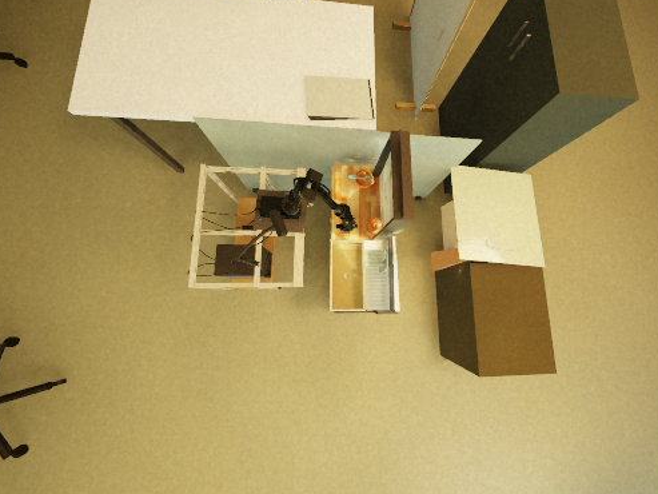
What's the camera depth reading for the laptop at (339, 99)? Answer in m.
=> 1.17 m or so.
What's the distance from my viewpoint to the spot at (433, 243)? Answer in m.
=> It's about 1.78 m away.
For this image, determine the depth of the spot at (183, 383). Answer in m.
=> Its depth is about 1.63 m.
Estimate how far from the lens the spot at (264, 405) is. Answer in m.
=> The spot at (264, 405) sits about 1.60 m away.
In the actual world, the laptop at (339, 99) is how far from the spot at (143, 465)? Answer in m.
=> They're about 2.25 m apart.
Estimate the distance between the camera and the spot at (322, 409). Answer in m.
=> 1.59 m from the camera.
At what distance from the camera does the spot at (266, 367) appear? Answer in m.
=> 1.64 m from the camera.
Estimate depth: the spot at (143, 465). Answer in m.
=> I'd estimate 1.55 m.
